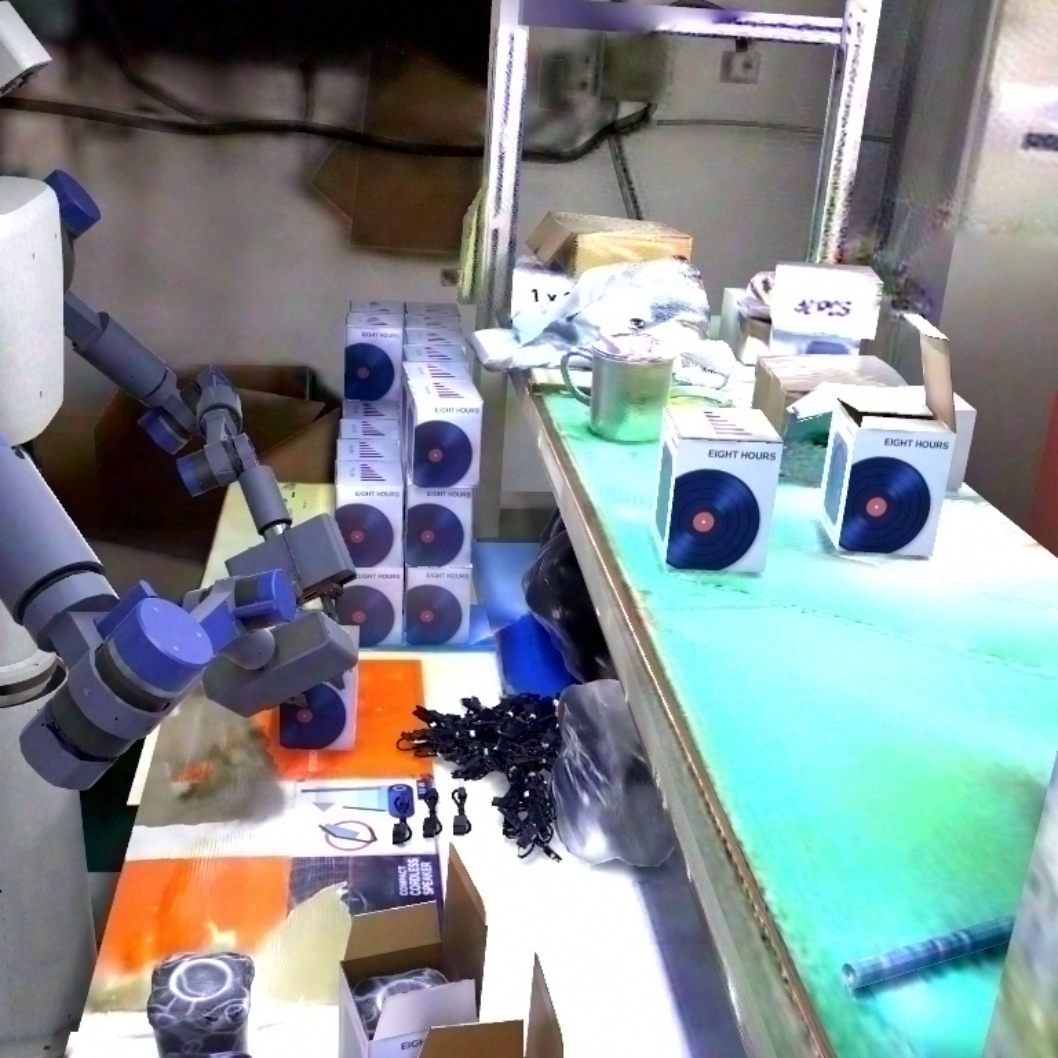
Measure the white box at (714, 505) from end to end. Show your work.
Real size ≈ 15.1 cm
Opposite edges: (707, 570), (725, 408)
Size in the image = sqrt((725 - 707)^2 + (570 - 408)^2) = 163 px
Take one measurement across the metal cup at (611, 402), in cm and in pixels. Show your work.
Real size ≈ 9.0 cm
Opposite edges: (607, 436), (617, 360)
Size in the image = sqrt((617 - 607)^2 + (436 - 360)^2) = 77 px
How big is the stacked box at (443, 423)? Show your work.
Real size ≈ 15.2 cm
Opposite edges: (442, 487), (445, 380)
Size in the image = sqrt((445 - 442)^2 + (487 - 380)^2) = 107 px
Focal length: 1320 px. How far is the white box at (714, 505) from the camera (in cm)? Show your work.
Distance from the camera = focal length * real size / size in the image = 1320 * 15.1 / 163 = 122.3 cm
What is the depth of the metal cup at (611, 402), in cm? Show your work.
Distance from the camera = focal length * real size / size in the image = 1320 * 9.0 / 77 = 154.3 cm
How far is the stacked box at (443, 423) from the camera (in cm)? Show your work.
Distance from the camera = focal length * real size / size in the image = 1320 * 15.2 / 107 = 187.5 cm
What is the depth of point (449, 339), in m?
2.05
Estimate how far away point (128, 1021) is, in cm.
117.6
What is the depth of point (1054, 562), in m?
1.25
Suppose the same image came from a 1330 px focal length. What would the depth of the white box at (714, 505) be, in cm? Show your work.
Distance from the camera = focal length * real size / size in the image = 1330 * 15.1 / 163 = 123.2 cm
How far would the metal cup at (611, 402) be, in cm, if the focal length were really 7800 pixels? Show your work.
Distance from the camera = focal length * real size / size in the image = 7800 * 9.0 / 77 = 911.7 cm
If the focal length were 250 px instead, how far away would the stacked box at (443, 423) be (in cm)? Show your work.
Distance from the camera = focal length * real size / size in the image = 250 * 15.2 / 107 = 35.5 cm
